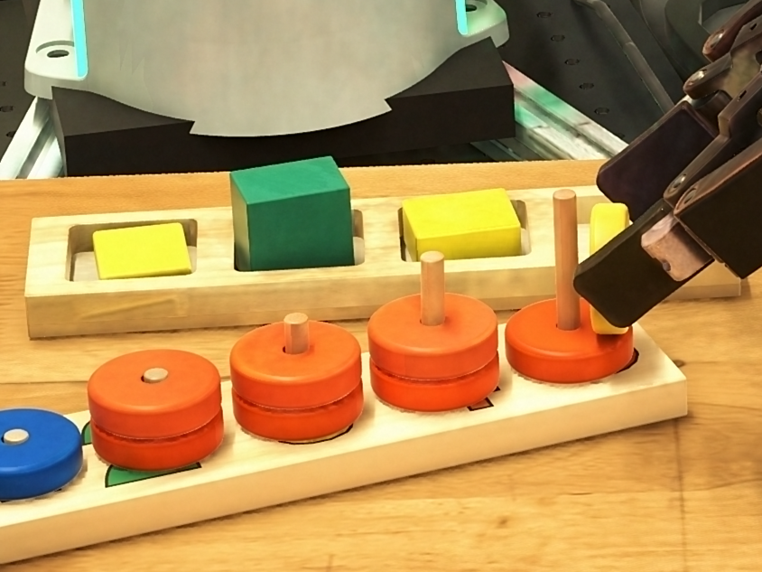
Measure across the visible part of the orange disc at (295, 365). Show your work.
True size ≈ 3.7 cm
Edge pixels: (230, 367), (362, 363)
Size in pixels = √((362 − 230)² + (367 − 363)²) = 132 px
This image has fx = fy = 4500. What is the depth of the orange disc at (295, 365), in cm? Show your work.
Distance = focal length × true size ÷ size in pixels = 4500 × 3.7 ÷ 132 = 126.1 cm
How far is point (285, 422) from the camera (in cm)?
124.8
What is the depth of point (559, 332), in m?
1.28
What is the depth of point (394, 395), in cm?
126.5
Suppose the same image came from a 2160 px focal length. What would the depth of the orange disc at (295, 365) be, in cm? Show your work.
Distance = focal length × true size ÷ size in pixels = 2160 × 3.7 ÷ 132 = 60.5 cm
